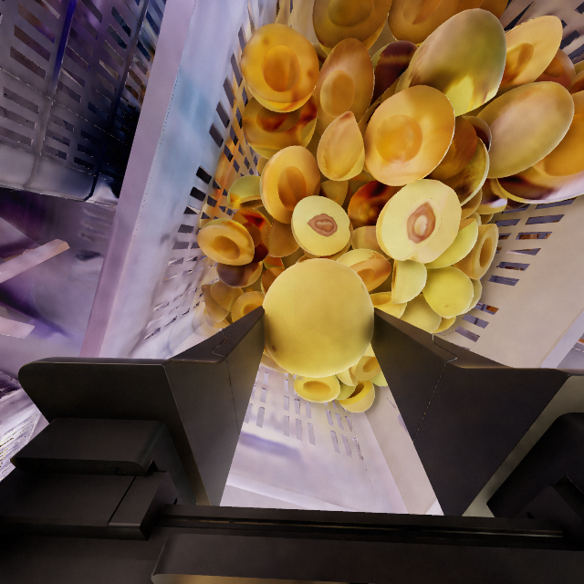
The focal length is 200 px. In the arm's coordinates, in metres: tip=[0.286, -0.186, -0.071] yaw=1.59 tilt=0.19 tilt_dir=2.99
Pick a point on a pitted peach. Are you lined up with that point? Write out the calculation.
Pitted peach: pixel (411, 150)
Going straight down, the gripper lands at: (314, 313)
Error right in the picture ≈ 0.079 m
Error up in the picture ≈ 0.110 m
Picture right, in the arm's axes = (cos(yaw), sin(yaw)) = (cos(1.59), sin(1.59)) = (-0.019, 1.000)
Picture up, in the arm's axes = (-sin(yaw), cos(yaw)) = (-1.000, -0.019)
Move = error right * picture right + error up * picture up = 0.079 * (-0.019, 1.000) + 0.110 * (-1.000, -0.019) = (-0.112, 0.077) m
Target = tip + move = (0.286, -0.186) + (-0.112, 0.077) = (0.174, -0.109) m
Length of the move = sqrt((-0.112)^2 + 0.077^2) = 0.136 m
Lined up (within 0.02 m)? 0.136 >= 0.02, so no
